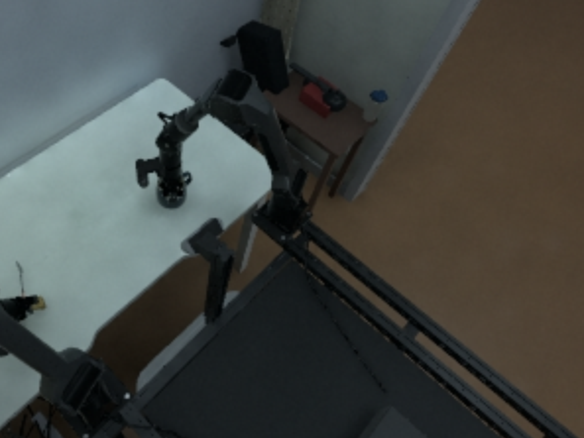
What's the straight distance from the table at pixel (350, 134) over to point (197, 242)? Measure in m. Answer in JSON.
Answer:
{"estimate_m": 1.21}
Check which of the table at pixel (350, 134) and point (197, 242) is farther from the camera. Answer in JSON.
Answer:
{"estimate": "table at pixel (350, 134)"}
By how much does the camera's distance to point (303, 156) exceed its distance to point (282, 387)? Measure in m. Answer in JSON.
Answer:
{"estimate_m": 1.38}
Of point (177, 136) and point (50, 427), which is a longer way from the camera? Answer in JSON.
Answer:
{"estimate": "point (50, 427)"}
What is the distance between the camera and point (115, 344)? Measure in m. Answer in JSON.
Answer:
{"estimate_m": 1.82}
